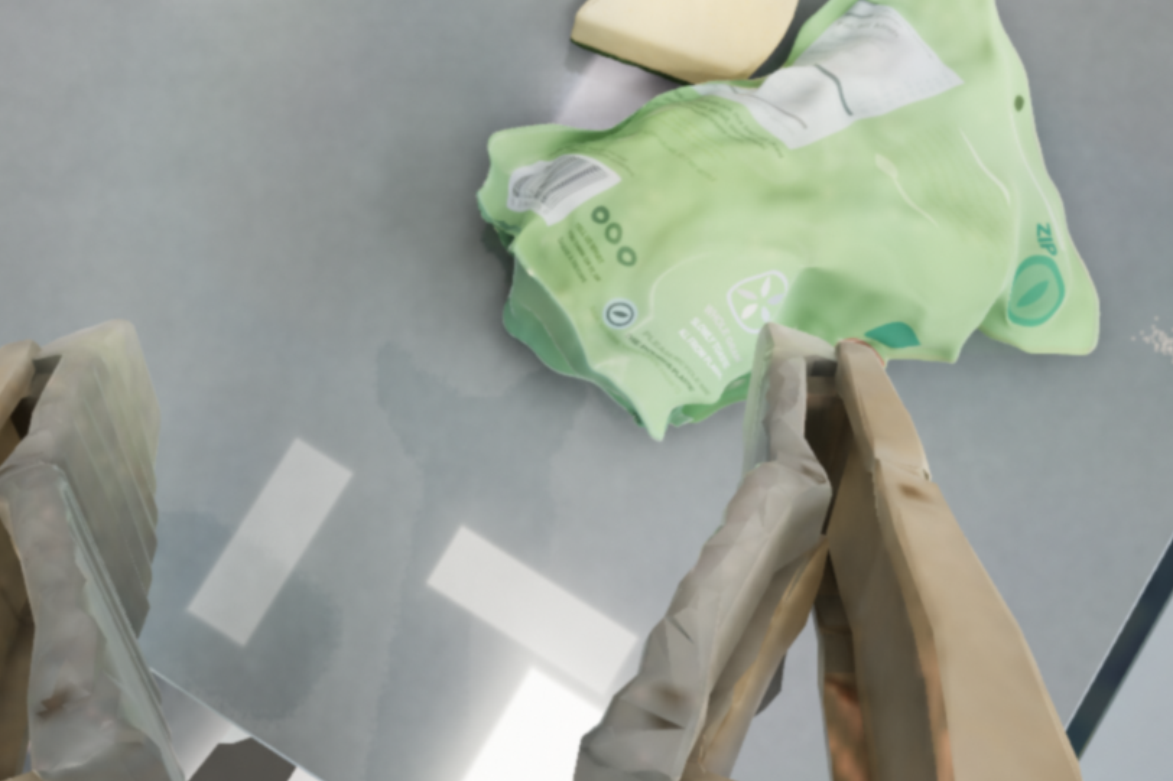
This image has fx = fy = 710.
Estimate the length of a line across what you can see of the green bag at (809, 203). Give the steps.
Real span ≈ 19.7 cm
Opposite edges: (507, 300), (1035, 131)
Span in the image = √((1035 − 507)² + (300 − 131)²) = 554 px
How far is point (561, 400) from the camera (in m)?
0.275
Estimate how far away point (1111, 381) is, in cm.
27.6
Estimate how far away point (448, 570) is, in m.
0.271
